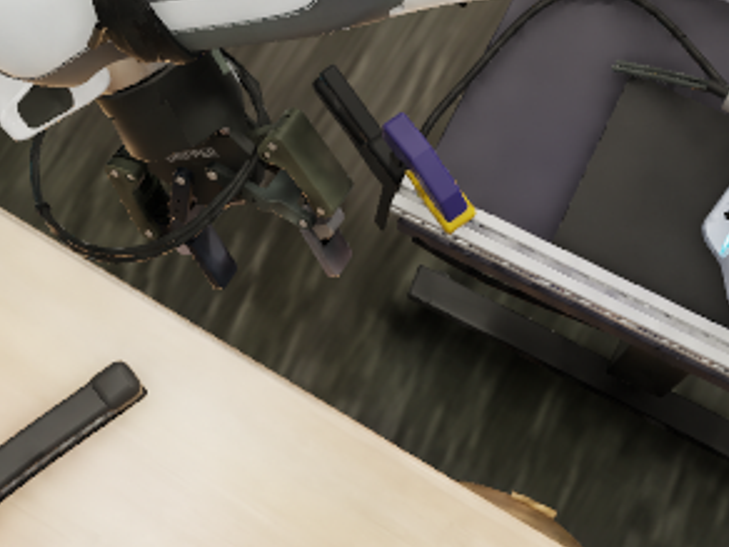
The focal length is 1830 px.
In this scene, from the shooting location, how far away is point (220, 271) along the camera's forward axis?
1117 millimetres

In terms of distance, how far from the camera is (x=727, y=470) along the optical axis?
229.4cm

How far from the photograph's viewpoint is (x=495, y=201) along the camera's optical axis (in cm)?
136.6

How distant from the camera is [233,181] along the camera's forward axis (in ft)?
3.355

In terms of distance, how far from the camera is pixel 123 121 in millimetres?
1008

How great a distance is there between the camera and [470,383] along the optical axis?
2.313m

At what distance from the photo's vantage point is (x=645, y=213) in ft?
4.436

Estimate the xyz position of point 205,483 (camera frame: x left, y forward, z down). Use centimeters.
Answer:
(11.0, 125.9, 14.5)

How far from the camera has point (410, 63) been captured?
240.8 centimetres

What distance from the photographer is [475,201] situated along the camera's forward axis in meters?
1.365
